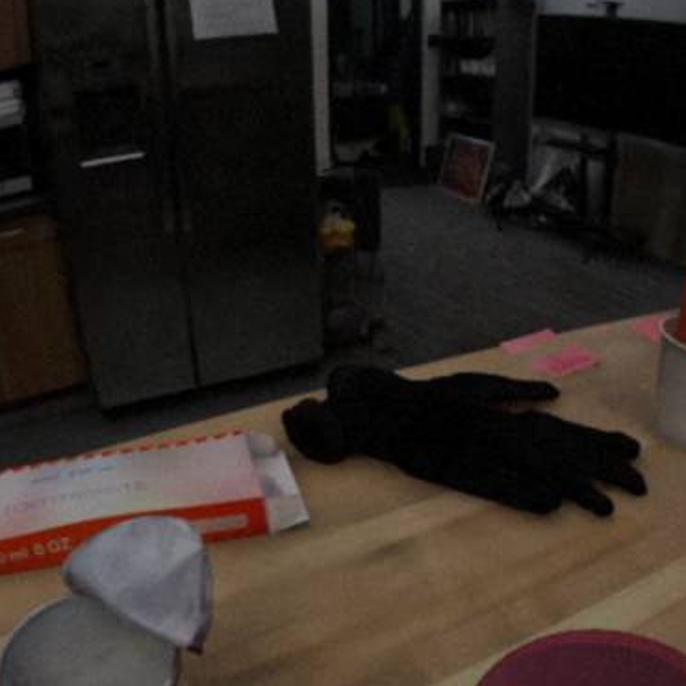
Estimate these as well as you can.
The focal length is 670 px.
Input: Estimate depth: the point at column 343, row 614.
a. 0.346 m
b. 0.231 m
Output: a
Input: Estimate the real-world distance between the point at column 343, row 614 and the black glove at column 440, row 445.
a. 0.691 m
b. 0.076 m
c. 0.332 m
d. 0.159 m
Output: d
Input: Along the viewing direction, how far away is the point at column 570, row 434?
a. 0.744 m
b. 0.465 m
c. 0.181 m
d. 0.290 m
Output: b
